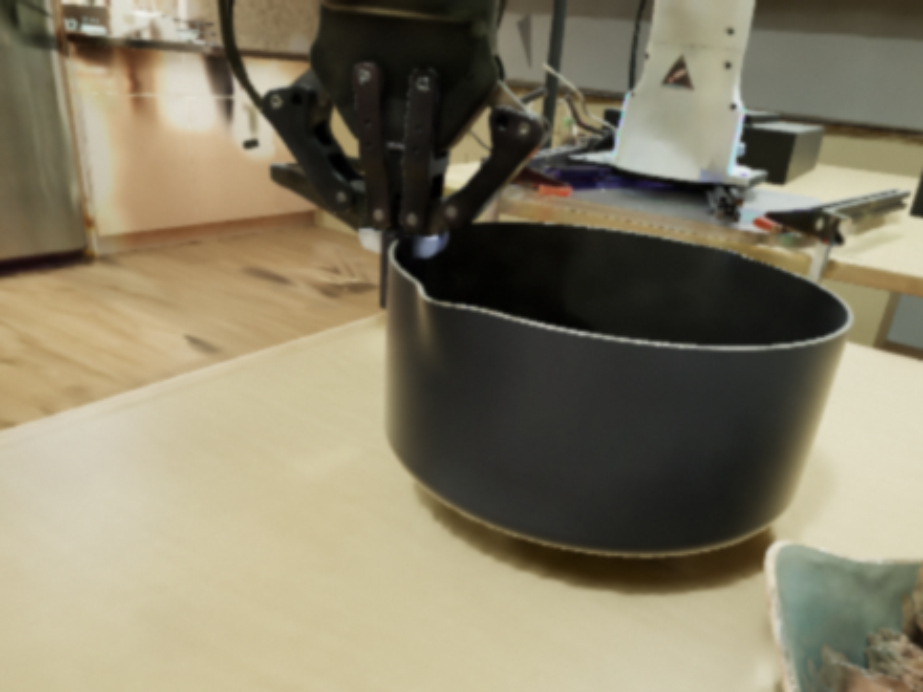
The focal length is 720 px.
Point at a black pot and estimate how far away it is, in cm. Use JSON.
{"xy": [710, 399], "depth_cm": 24.8}
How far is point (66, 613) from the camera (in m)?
0.259
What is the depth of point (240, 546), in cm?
30.3
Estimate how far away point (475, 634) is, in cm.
27.0
